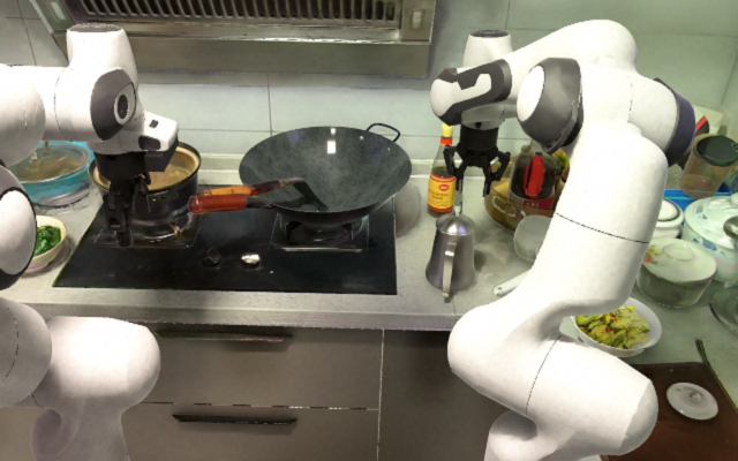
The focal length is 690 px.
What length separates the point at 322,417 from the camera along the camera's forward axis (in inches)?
66.50

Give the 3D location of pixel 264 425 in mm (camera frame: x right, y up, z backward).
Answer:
(-260, -487, -1710)

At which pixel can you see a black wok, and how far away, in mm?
(359,165), 1765 mm

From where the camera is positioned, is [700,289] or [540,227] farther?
[540,227]

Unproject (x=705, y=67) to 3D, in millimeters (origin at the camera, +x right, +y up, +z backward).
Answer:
(862, 418, -1759)

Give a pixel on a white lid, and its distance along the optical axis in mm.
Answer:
[677, 397], 1255 mm

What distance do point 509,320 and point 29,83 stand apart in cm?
57.3

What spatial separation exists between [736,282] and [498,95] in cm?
91.0

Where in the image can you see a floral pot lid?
[682, 255]

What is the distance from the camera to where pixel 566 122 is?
0.778 m

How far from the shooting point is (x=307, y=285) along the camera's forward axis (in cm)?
152.0

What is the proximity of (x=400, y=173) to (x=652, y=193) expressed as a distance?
37.51 inches

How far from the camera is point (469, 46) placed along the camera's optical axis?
1240 millimetres

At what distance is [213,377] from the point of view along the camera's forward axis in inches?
63.67

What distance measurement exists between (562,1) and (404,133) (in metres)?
0.519

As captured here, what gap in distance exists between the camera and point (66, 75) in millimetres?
870

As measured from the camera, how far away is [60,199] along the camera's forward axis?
1742 mm

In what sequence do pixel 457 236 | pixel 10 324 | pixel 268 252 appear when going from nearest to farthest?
pixel 10 324, pixel 457 236, pixel 268 252

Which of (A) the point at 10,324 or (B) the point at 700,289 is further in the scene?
(B) the point at 700,289

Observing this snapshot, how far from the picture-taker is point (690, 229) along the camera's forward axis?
1550mm
